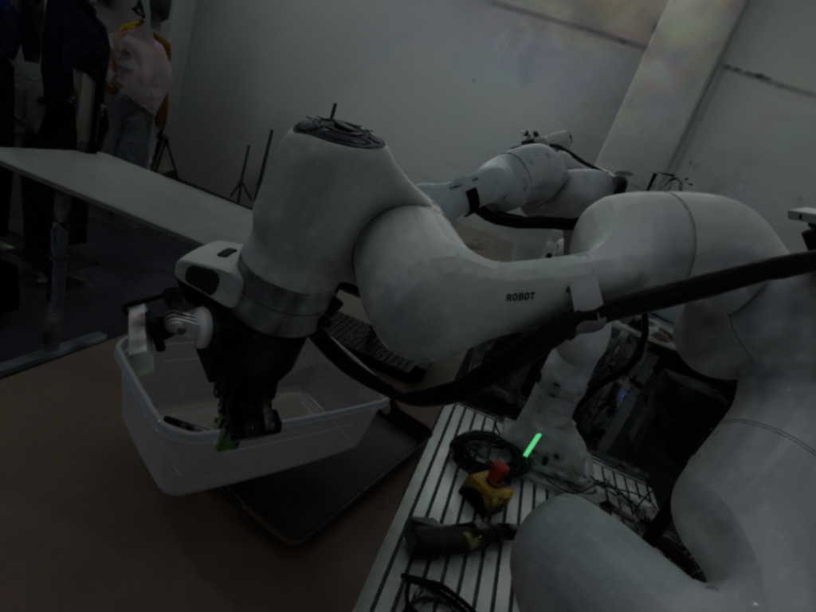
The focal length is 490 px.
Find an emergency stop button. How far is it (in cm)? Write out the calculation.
Pixel: (488, 485)
Endpoints: (477, 472), (507, 506)
Apparent span = sqrt((507 - 477)**2 + (506 - 472)**2) = 45 px
Actual span ~ 9.1 cm
Distance from the camera = focal length * actual span / apparent span = 490 * 9.1 / 45 = 99.1 cm
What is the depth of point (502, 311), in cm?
36.4
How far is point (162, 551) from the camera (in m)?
0.564
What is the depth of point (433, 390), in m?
0.429
